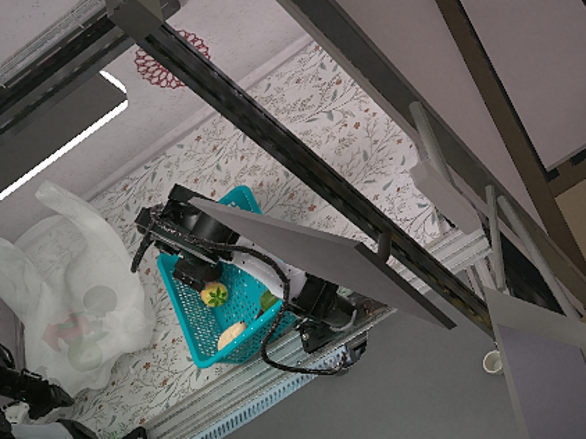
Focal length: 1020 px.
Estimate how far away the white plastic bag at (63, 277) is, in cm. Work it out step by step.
True span ≈ 38.7 cm
Edge pixels: (39, 222), (109, 379)
Span in the image = sqrt((109 - 39)^2 + (379 - 222)^2) = 172 px
Depth = focal length * true span / span in the image = 1020 * 38.7 / 172 = 229.5 cm
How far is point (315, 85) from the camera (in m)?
2.34
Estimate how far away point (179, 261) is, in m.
2.07
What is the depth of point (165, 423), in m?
2.13
